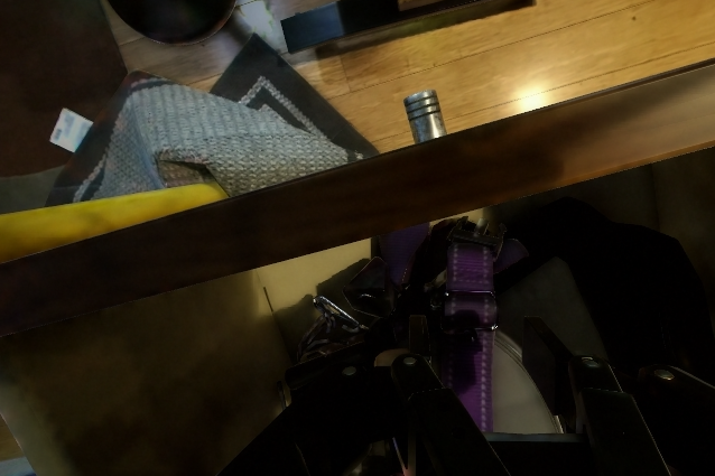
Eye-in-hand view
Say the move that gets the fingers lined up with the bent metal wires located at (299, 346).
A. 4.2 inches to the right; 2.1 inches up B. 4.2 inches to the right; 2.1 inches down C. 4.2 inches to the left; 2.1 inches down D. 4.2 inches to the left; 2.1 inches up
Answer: C
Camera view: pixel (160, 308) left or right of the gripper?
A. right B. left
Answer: B
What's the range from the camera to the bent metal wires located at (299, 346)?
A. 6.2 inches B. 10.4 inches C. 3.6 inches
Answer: B
